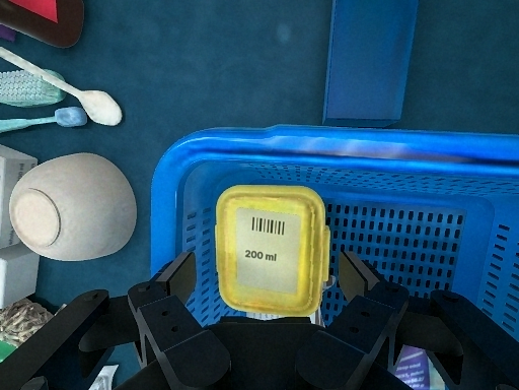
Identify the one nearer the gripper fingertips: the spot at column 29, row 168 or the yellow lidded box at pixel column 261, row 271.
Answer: The yellow lidded box at pixel column 261, row 271.
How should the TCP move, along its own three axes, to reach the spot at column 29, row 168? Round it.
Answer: Left 0.27 m / up 0.05 m / forward 0.12 m.
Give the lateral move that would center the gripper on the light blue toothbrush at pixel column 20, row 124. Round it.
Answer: Left 0.26 m.
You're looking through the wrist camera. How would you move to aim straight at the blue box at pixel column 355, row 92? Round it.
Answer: Right 0.06 m / up 0.11 m.
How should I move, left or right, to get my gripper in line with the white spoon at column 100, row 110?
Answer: Left.
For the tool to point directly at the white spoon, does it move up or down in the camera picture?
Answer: Up.
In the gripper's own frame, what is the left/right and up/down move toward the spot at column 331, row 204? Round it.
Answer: Right 0.06 m / up 0.02 m.
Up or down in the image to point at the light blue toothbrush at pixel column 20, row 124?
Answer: Up.
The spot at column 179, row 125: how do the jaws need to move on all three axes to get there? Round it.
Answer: Left 0.09 m / up 0.10 m / forward 0.10 m.
